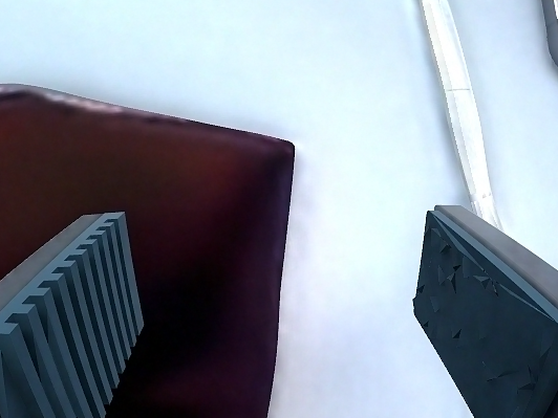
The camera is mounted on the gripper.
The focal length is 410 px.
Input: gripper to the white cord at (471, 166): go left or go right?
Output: For the white cord at (471, 166), it's right.
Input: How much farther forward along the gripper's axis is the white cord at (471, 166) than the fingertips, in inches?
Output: 1.9 in in the pointing direction.
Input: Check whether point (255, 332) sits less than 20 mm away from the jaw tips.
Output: nope
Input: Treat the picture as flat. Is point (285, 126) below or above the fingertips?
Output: In the picture, point (285, 126) is above the fingertips.
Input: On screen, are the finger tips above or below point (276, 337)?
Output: In the photo, the finger tips are above point (276, 337).
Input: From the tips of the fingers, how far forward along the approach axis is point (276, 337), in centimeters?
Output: Around 3.0 cm to go.
